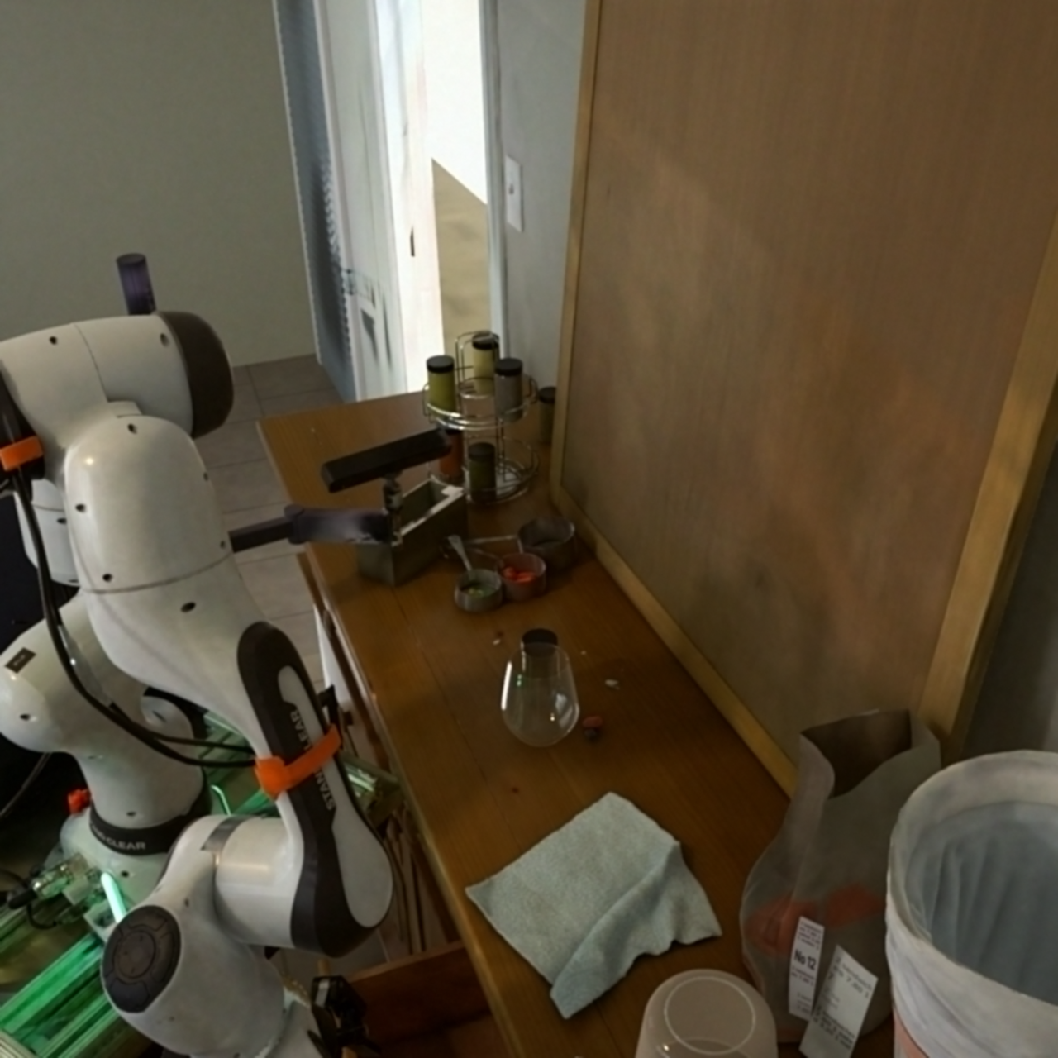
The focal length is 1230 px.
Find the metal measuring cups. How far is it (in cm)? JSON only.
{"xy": [546, 545], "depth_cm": 181.0}
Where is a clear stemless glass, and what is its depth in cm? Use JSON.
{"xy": [543, 666], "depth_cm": 146.7}
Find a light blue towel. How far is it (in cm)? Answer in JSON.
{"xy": [643, 893], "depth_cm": 123.5}
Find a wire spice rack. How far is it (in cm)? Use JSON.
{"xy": [506, 483], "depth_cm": 196.9}
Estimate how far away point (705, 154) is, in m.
1.353
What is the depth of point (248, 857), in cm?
91.9
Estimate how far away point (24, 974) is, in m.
1.317
